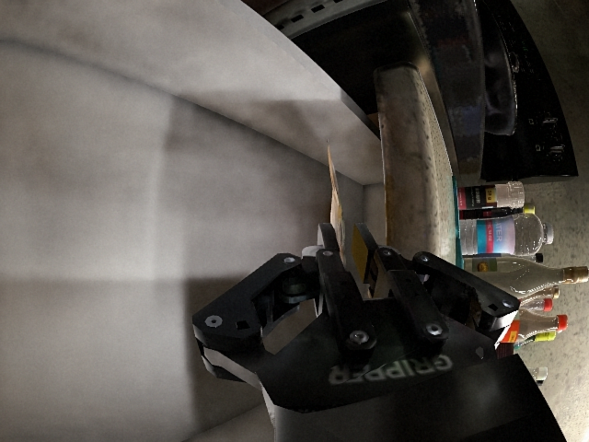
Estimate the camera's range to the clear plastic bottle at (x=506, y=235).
Around 15.7 inches.
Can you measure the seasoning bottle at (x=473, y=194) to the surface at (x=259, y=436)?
Just about 19.0 inches.
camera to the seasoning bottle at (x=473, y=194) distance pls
That's 16.2 inches.
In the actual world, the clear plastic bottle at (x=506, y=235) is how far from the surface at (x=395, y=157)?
Looks like 16.0 inches.
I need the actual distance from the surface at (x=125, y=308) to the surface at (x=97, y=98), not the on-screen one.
It comes to 4.6 inches.
